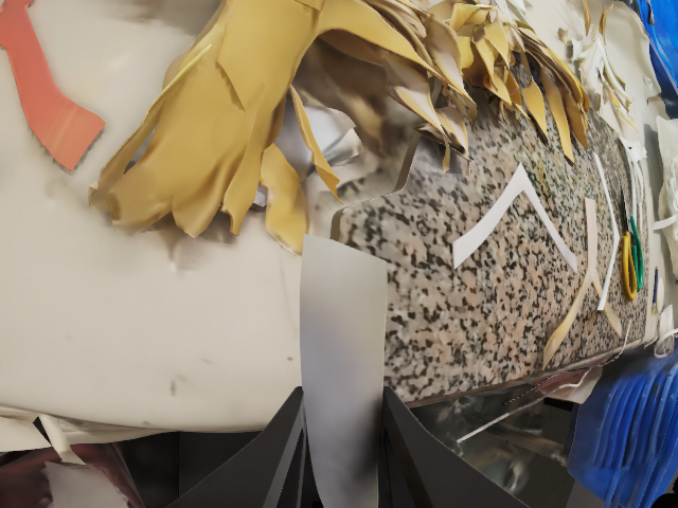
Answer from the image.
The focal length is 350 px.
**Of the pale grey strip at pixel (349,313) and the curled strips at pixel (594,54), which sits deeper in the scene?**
the curled strips

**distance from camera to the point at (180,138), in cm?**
around 14.9 cm

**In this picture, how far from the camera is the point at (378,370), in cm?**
around 10.9 cm

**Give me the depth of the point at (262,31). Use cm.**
around 14.8 cm

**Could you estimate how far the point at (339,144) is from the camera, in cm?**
around 21.4 cm

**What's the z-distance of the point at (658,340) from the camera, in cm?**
around 51.9 cm

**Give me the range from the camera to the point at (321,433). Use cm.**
around 10.8 cm

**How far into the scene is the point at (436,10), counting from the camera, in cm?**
around 24.6 cm

